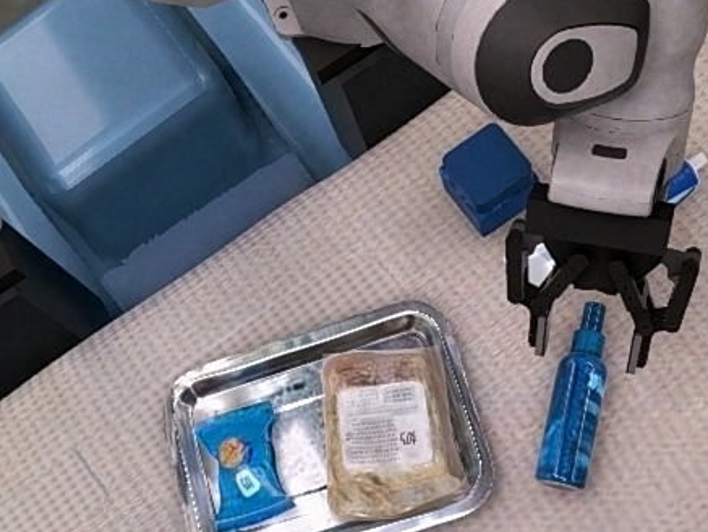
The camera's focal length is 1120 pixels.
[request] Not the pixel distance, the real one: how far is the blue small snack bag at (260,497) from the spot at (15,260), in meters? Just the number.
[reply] 0.337
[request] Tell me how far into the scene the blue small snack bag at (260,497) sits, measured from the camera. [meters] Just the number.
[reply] 0.922
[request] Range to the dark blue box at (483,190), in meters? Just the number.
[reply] 0.933
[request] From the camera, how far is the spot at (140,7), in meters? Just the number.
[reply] 1.103
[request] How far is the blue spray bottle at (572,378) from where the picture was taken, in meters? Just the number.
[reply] 0.881
